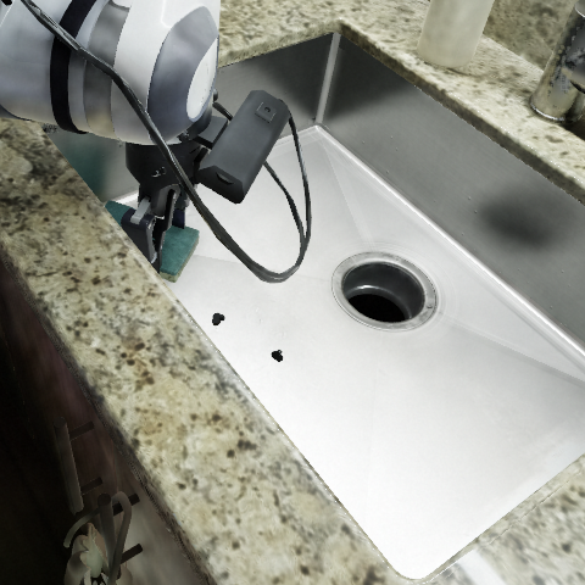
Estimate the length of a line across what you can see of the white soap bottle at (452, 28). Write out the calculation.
Actual size ≈ 5.9 cm
Edges: (425, 20), (480, 37)
Size in pixels = √((480 − 425)² + (37 − 20)²) = 58 px
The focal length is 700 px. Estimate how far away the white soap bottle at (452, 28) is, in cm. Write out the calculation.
Depth = focal length × actual size ÷ size in pixels = 700 × 5.9 ÷ 58 = 71.2 cm
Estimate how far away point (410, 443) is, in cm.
63.8
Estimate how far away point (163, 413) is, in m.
0.46
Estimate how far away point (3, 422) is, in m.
1.42
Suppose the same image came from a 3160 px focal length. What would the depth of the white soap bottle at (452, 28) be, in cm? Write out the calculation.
Depth = focal length × actual size ÷ size in pixels = 3160 × 5.9 ÷ 58 = 321.4 cm
